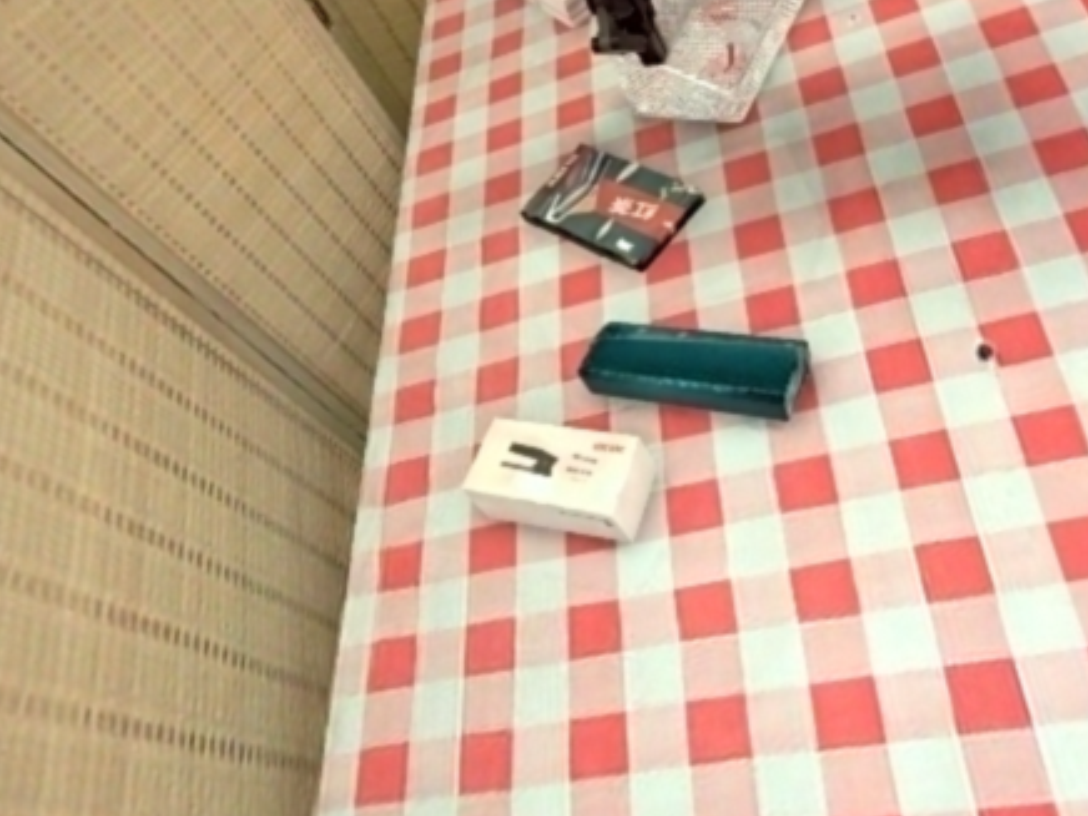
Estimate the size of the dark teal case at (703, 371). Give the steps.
Real size ~ 17.3 cm
Edge pixels: (581, 359), (802, 381)
Size in the image = sqrt((802 - 581)**2 + (381 - 359)**2) = 222 px
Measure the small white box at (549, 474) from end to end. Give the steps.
Real size ~ 13.3 cm
Edge pixels: (474, 461), (648, 492)
Size in the image = sqrt((648 - 474)**2 + (492 - 461)**2) = 177 px
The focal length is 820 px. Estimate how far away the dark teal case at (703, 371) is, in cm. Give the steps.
Distance from the camera = focal length * real size / size in the image = 820 * 17.3 / 222 = 63.9 cm
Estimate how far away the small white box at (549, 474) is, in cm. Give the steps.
Distance from the camera = focal length * real size / size in the image = 820 * 13.3 / 177 = 61.6 cm
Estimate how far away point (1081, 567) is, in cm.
49.3
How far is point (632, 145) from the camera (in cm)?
79.9
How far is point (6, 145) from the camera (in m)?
0.60
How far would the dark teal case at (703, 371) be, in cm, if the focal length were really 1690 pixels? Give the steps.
Distance from the camera = focal length * real size / size in the image = 1690 * 17.3 / 222 = 131.7 cm
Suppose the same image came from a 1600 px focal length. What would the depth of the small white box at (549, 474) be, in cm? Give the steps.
Distance from the camera = focal length * real size / size in the image = 1600 * 13.3 / 177 = 120.2 cm
